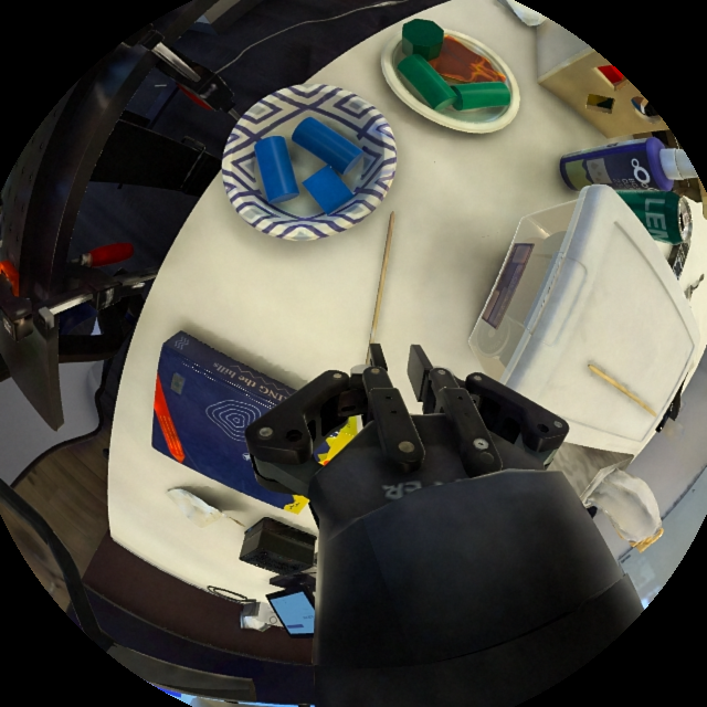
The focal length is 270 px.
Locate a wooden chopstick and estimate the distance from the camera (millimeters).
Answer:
(372, 338), 276 millimeters

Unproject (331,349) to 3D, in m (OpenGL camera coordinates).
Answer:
(-0.023, 0.004, -0.286)

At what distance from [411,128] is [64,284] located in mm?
357

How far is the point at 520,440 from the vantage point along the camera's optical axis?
0.10m

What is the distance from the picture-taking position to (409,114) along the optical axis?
0.18 m

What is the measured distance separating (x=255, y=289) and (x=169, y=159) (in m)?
0.23

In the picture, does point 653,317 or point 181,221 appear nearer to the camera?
point 653,317

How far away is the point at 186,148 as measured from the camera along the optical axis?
234mm

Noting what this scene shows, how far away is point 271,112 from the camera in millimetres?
160

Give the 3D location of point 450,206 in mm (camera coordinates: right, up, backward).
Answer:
(95, 145, -224)

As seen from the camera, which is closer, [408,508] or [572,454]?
[408,508]

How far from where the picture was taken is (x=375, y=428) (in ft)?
0.31

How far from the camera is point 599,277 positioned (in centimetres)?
12.6

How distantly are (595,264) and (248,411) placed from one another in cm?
33.6

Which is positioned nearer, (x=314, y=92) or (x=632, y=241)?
(x=632, y=241)

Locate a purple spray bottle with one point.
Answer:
[590, 172]

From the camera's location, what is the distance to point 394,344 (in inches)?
11.19

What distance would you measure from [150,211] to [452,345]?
1289 mm

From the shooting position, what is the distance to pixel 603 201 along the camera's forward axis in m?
0.10
